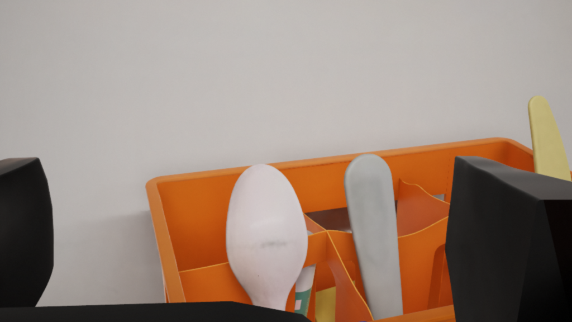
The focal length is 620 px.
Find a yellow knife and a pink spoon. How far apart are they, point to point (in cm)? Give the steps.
Yellow knife: at (545, 156), depth ~ 27.6 cm
Pink spoon: at (259, 202), depth ~ 24.0 cm
Gap in the image plane ~ 12.7 cm
Depth gap = 27.6 - 24.0 = 3.6 cm
Total distance = sqrt(gap in the image plane**2 + depth gap**2) = sqrt(12.7**2 + 3.6**2) = 13.2 cm
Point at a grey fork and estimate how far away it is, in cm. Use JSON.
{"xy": [371, 186], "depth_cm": 24.9}
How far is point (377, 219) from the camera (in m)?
0.251
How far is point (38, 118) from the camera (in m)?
0.304
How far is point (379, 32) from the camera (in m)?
0.335
